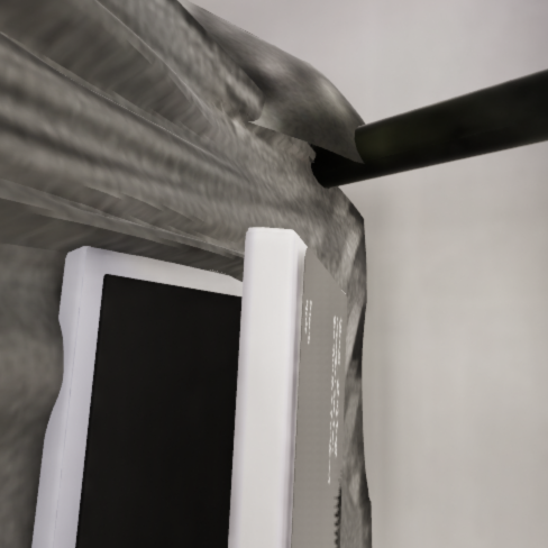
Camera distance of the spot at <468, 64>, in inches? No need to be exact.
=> 9 inches
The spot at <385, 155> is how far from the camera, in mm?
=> 189 millimeters
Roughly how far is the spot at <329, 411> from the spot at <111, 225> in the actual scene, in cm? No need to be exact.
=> 8 centimeters
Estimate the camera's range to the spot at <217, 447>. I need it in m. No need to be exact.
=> 0.13 meters
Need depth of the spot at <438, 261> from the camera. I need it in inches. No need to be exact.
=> 9 inches
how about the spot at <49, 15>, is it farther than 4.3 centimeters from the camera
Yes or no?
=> yes
